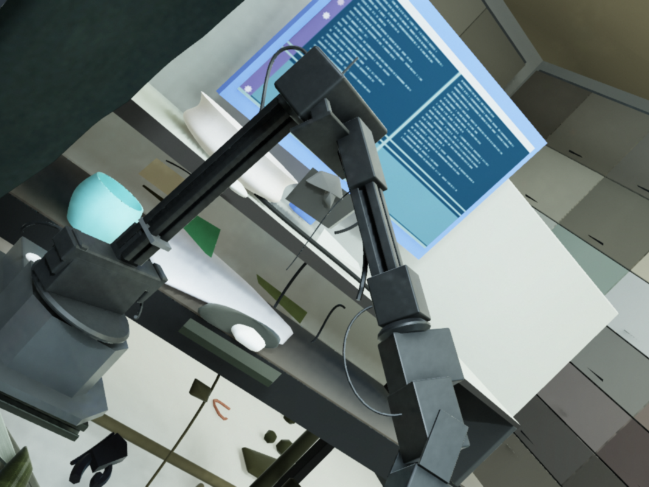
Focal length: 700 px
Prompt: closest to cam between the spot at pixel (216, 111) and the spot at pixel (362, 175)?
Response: the spot at pixel (362, 175)

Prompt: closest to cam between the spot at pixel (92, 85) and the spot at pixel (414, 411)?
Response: the spot at pixel (414, 411)

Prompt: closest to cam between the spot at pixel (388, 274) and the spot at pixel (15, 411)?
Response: the spot at pixel (388, 274)

